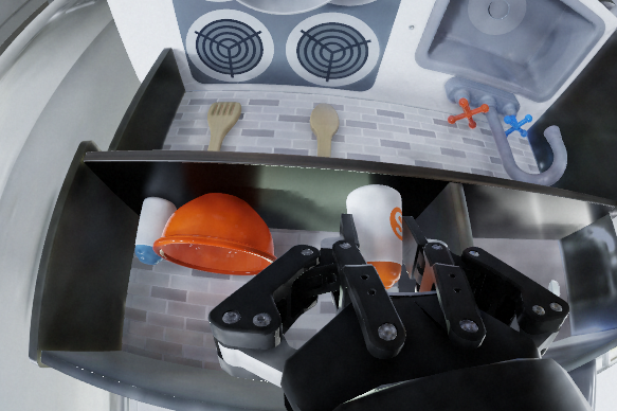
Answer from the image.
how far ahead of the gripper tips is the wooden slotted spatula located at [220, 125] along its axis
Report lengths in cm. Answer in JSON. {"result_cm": 20}
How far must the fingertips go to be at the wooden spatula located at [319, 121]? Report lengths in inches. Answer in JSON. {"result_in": 9}
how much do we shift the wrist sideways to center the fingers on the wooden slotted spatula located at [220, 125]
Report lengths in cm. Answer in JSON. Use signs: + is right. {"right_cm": -17}
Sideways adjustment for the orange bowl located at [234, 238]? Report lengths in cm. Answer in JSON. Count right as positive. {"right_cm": -9}
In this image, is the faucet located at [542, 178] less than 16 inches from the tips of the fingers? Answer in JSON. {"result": true}
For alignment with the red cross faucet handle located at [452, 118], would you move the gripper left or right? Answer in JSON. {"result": "right"}
